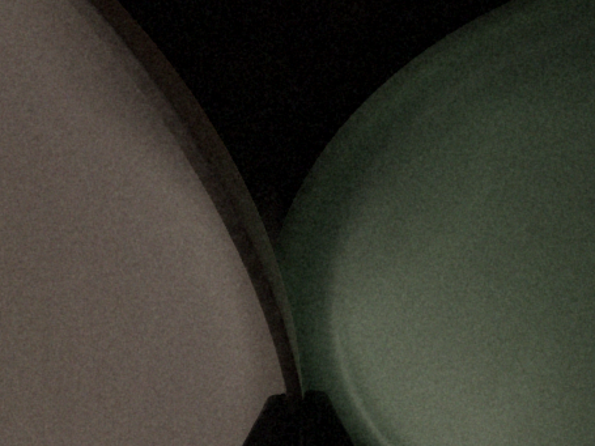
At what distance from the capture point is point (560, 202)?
0.489 ft

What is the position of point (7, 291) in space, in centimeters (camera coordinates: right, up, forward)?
(-5.7, -1.3, 11.8)

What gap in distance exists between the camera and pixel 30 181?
0.339ft

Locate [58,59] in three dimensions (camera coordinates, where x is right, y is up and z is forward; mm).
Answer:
(-36, 25, 91)

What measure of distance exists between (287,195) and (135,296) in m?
0.069

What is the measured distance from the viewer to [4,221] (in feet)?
0.359

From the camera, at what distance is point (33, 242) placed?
11.0 centimetres

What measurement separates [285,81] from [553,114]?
65 millimetres

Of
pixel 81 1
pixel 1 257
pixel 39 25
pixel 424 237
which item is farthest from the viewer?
pixel 424 237

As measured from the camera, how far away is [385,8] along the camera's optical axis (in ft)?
0.473

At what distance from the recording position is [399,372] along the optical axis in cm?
17.8

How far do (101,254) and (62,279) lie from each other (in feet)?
0.039

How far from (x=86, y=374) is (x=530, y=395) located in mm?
120

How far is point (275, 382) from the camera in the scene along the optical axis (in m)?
0.106

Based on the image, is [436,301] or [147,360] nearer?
[147,360]

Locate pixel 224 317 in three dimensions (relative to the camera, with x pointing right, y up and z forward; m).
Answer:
(-0.013, -0.016, 0.104)

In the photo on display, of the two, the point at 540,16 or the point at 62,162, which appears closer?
the point at 62,162

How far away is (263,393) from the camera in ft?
0.359

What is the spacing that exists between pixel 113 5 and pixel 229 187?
27 mm

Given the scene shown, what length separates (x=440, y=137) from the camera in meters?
0.149

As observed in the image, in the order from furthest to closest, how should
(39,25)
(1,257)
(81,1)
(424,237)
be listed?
(424,237) → (1,257) → (39,25) → (81,1)

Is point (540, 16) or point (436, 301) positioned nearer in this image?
point (540, 16)

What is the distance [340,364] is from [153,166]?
107 millimetres
